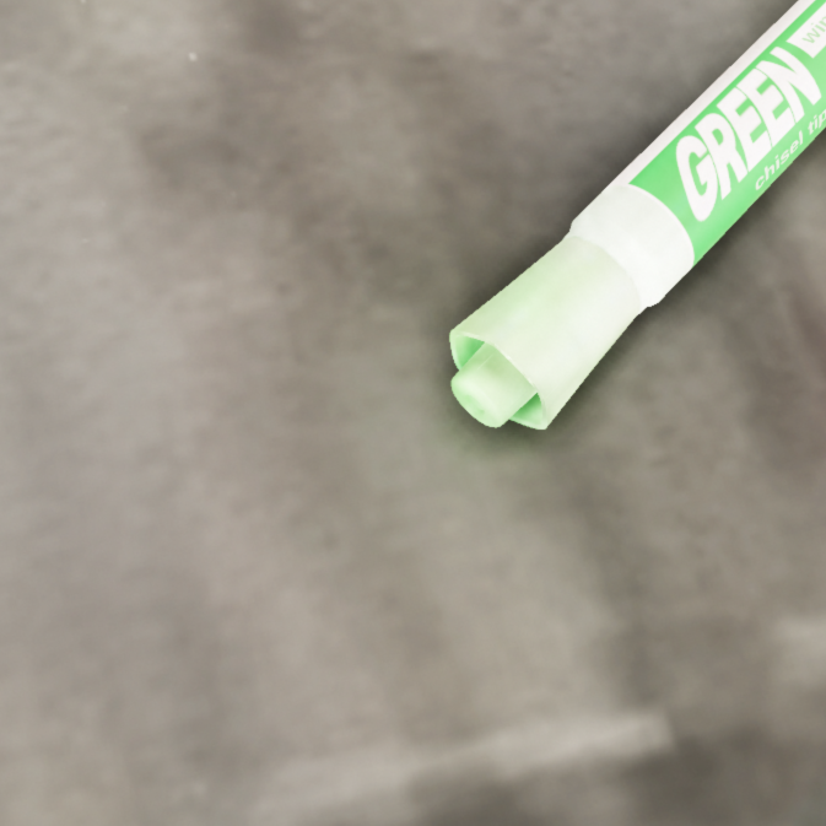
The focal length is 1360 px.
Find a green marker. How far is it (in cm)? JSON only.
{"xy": [692, 212], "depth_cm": 20.3}
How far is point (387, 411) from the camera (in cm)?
20.0
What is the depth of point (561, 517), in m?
0.199
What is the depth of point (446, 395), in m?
0.203
